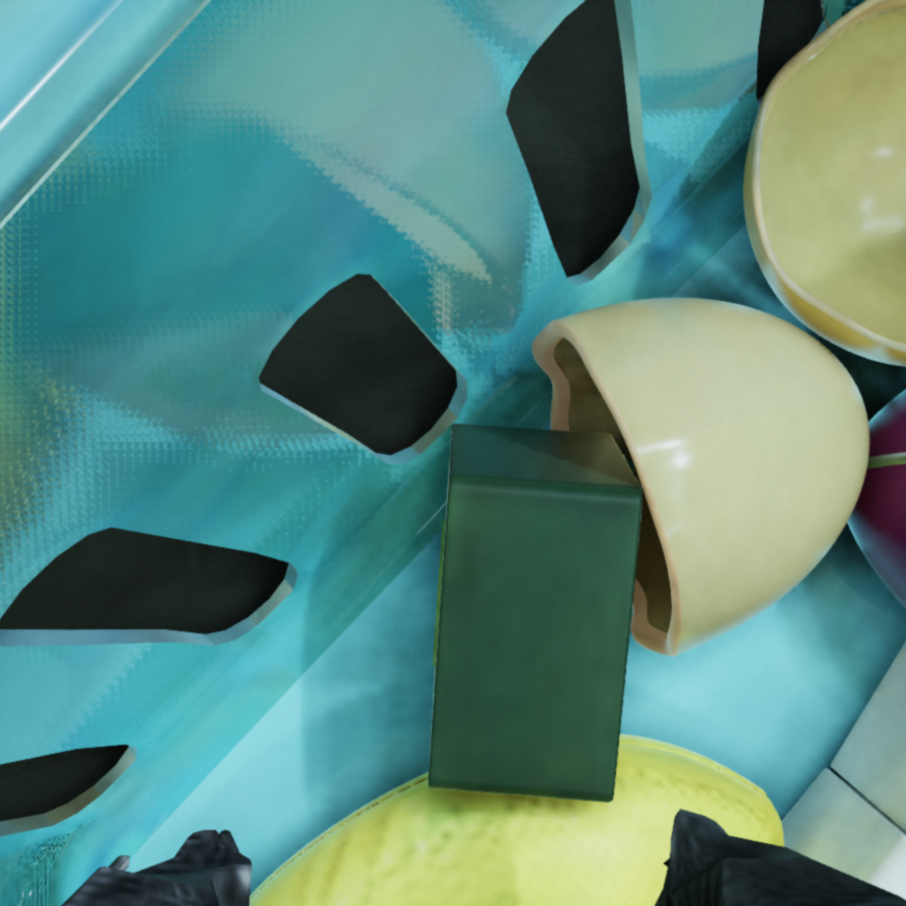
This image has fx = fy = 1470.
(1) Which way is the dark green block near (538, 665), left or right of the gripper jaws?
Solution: right
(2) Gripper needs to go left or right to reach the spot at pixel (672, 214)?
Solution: right
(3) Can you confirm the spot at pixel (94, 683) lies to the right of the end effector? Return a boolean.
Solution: false
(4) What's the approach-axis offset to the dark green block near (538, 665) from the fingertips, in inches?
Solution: about 1 in
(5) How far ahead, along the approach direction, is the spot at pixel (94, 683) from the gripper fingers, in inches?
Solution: about 1 in
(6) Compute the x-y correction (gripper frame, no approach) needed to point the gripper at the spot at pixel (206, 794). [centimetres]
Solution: 3 cm left; 3 cm down
